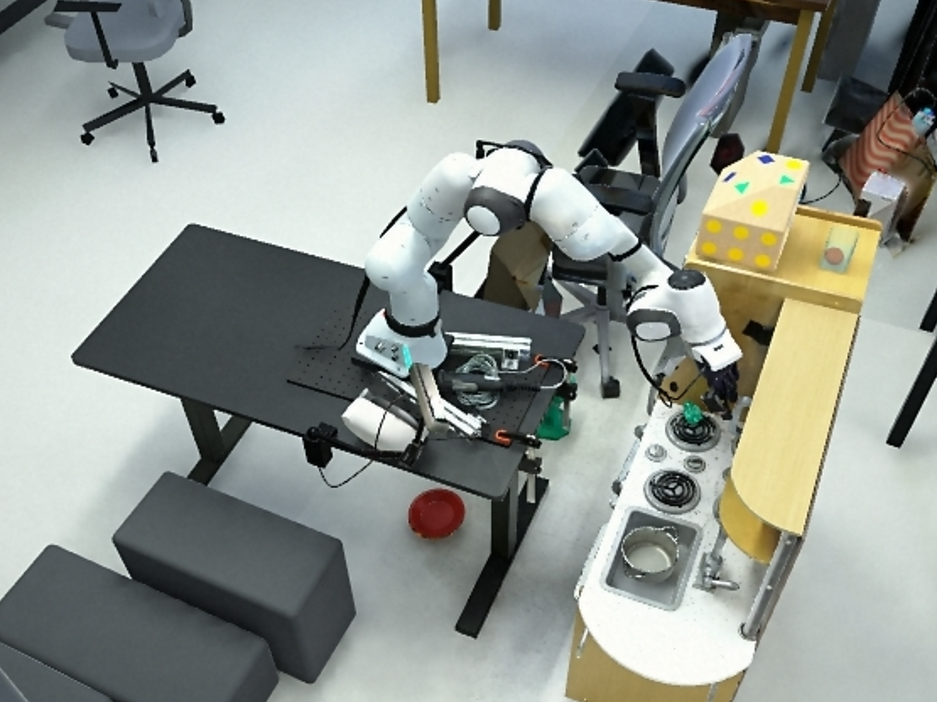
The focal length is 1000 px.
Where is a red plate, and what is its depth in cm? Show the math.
Position in the image: (443, 510)
Edge pixels: (418, 531), (455, 493)
Apparent size = √((455 − 418)² + (531 − 493)²) = 53 px
Physical size ≈ 16.9 cm
Depth = focal length × physical size / apparent size = 1000 × 16.9 / 53 = 318.9 cm
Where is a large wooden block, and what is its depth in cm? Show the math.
Position in the image: (742, 232)
Edge pixels: (733, 263), (766, 153)
Apparent size = √((766 − 733)² + (263 − 153)²) = 115 px
Physical size ≈ 24.2 cm
Depth = focal length × physical size / apparent size = 1000 × 24.2 / 115 = 210.4 cm
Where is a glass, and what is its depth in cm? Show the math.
Position in the image: (846, 242)
Edge pixels: (831, 271), (846, 228)
Apparent size = √((846 − 831)² + (271 − 228)²) = 46 px
Physical size ≈ 9.7 cm
Depth = focal length × physical size / apparent size = 1000 × 9.7 / 46 = 210.9 cm
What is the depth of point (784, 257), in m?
2.257
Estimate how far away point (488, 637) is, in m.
2.846
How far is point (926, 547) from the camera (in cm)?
293.5
